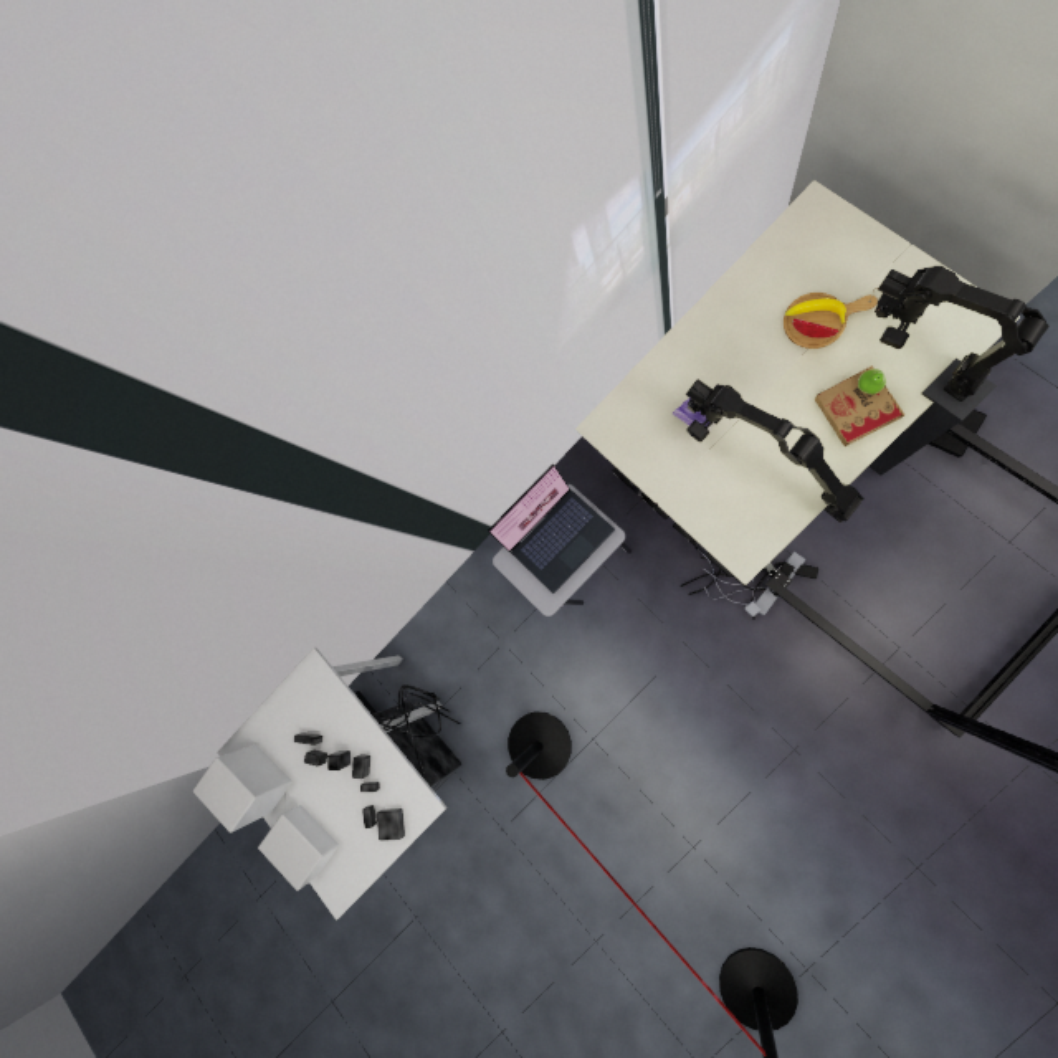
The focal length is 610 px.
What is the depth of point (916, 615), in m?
2.486
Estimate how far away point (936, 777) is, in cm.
239.9
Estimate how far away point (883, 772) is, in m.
2.446
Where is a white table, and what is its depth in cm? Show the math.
Location: (324, 729)
Edge pixels: (272, 692), (417, 838)
Span in the image = sqrt((417 - 272)^2 + (838 - 692)^2) = 206 px
Actual span: about 80.4 cm
Depth = focal length * actual span / span in the image = 610 * 80.4 / 206 = 238.1 cm
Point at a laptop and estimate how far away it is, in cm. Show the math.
Location: (566, 529)
Edge pixels: (520, 497), (585, 560)
Span in the image = sqrt((585 - 520)^2 + (560 - 497)^2) = 91 px
Actual span: about 33.3 cm
Depth = focal length * actual span / span in the image = 610 * 33.3 / 91 = 223.2 cm
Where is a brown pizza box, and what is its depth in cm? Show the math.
Location: (853, 419)
Edge pixels: (845, 380), (873, 433)
Span in the image = sqrt((873 - 845)^2 + (433 - 380)^2) = 60 px
Actual span: about 18.4 cm
Depth = focal length * actual span / span in the image = 610 * 18.4 / 60 = 187.1 cm
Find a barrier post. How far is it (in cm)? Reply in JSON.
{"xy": [549, 748], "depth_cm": 275.4}
